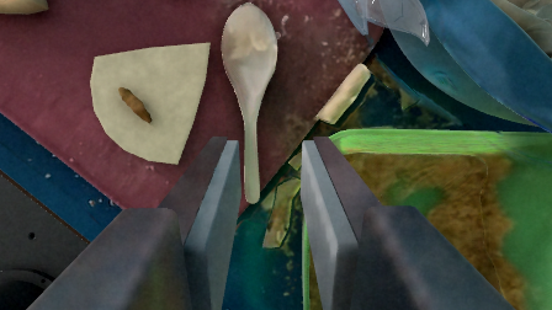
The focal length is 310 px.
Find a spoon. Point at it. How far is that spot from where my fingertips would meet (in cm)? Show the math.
Where the fingertips would meet: at (270, 168), depth ≈ 8.8 cm
Spoon: at (255, 28), depth ≈ 17.6 cm
Ahead = object depth − fingertip depth = 17.6 − 8.8 = 8.8 cm
Right of the fingertips ≈ -1.2 cm
Down from the fingertips ≈ -8.4 cm
Straight-line distance = √(ahead² + right² + down²) = √(8.8² + (-1.2)² + (-8.4)²) = 12.2 cm
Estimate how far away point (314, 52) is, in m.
0.181
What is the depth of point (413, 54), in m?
0.149
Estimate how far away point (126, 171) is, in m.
0.174
